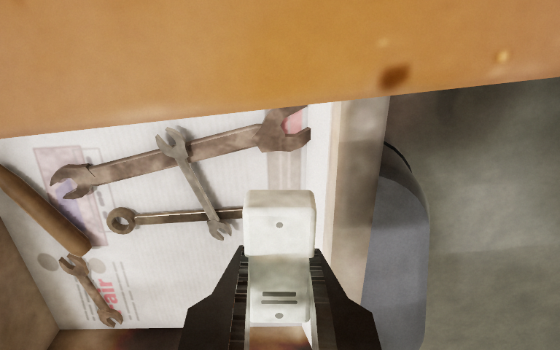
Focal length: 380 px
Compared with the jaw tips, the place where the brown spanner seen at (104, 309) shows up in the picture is lower.
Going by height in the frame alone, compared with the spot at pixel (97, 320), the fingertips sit higher.
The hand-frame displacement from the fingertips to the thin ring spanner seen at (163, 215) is 8.4cm left, 7.4cm down and 12.6cm forward.
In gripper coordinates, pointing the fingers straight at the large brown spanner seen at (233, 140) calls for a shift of 3.0cm left and 1.4cm down.
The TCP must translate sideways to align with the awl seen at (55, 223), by 16.0cm left.
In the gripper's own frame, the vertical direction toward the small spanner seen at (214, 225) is down.
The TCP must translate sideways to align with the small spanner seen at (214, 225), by 4.8cm left.
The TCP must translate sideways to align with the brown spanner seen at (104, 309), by 15.0cm left.
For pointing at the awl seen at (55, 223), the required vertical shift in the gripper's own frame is down.
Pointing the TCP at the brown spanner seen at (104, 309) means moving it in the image down.
